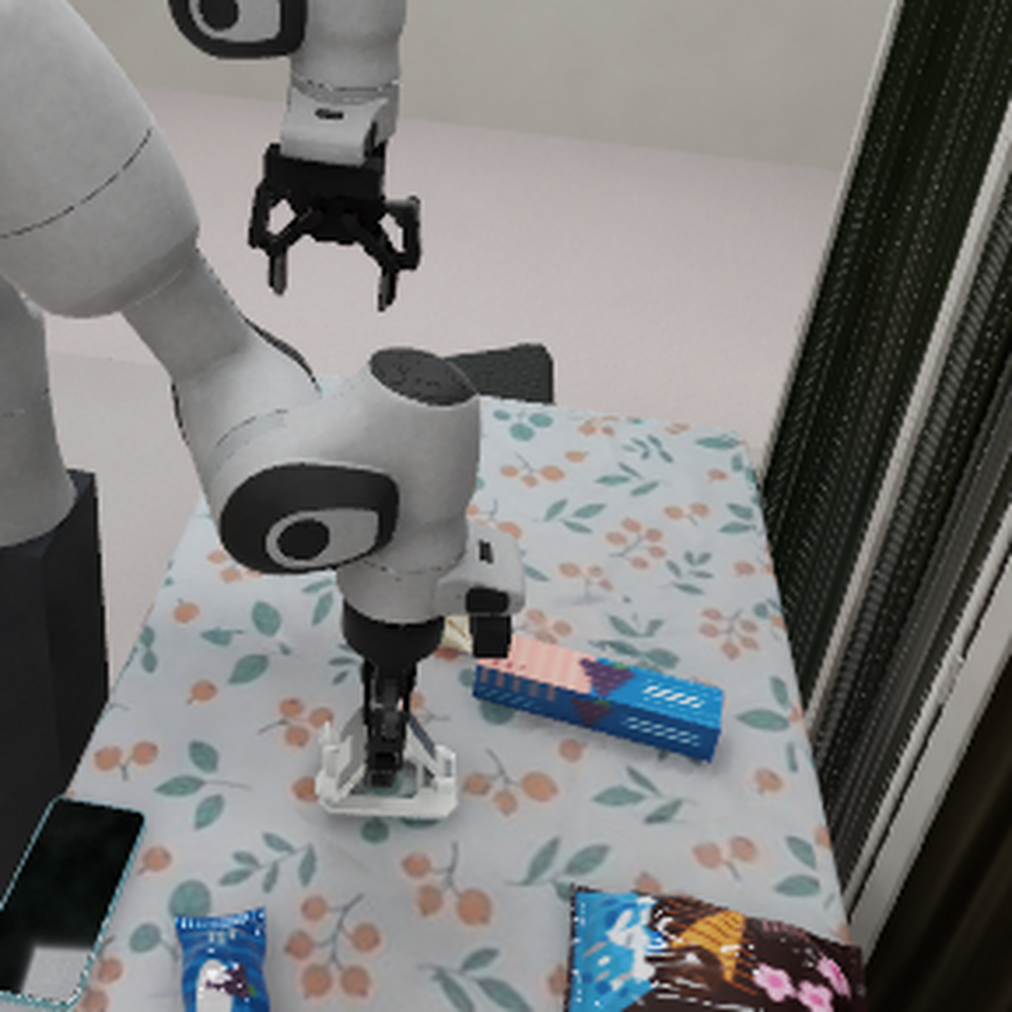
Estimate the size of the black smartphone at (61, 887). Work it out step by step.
True size ≈ 15.1 cm
Edge pixels: (16, 1004), (96, 802)
Size in pixels = sqrt((96 - 16)^2 + (1004 - 802)^2) = 217 px
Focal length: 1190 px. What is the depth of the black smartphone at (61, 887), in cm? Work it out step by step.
Distance from the camera = focal length * true size / size in pixels = 1190 * 15.1 / 217 = 82.8 cm
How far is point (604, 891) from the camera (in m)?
0.896
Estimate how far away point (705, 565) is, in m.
1.224
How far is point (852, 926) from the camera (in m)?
0.980
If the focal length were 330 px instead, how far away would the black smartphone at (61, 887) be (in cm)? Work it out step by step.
Distance from the camera = focal length * true size / size in pixels = 330 * 15.1 / 217 = 23.0 cm
